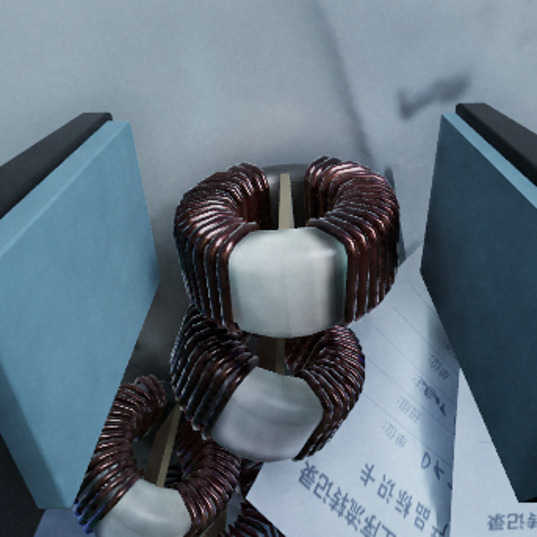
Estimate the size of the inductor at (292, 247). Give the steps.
Actual size ≈ 3.3 cm
Opposite edges: (178, 256), (399, 239)
Apparent size = √((399 - 178)² + (256 - 239)²) = 222 px
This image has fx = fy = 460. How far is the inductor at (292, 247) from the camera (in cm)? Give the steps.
Distance from the camera = focal length · actual size / apparent size = 460 · 3.3 / 222 = 6.8 cm
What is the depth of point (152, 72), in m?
0.084
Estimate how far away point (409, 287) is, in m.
0.101
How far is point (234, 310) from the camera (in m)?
0.067
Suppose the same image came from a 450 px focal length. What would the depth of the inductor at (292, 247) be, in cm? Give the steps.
Distance from the camera = focal length · actual size / apparent size = 450 · 3.3 / 222 = 6.7 cm
